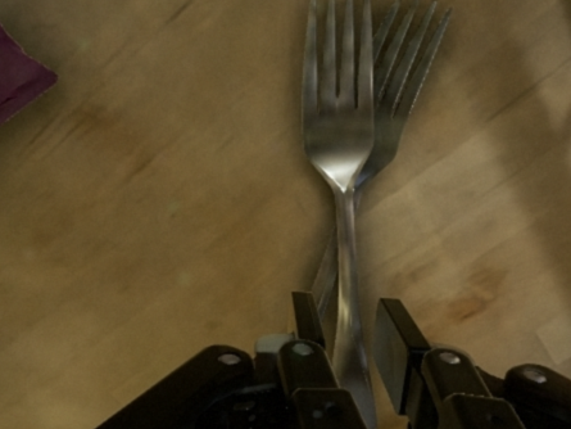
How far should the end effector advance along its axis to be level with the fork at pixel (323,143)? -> 0.041 metres
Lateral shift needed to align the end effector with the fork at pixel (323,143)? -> Left 0.004 metres
